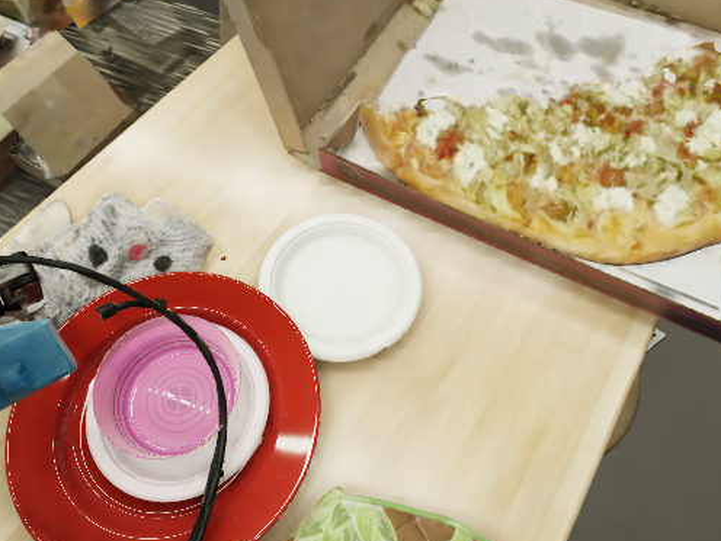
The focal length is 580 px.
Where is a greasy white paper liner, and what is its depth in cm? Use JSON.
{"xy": [540, 34], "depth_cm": 74.3}
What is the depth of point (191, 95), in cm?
71.0
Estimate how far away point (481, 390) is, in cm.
50.6
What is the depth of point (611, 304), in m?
0.547
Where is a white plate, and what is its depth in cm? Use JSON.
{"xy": [355, 284], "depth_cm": 55.2}
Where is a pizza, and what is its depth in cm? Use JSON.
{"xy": [715, 143], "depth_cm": 62.5}
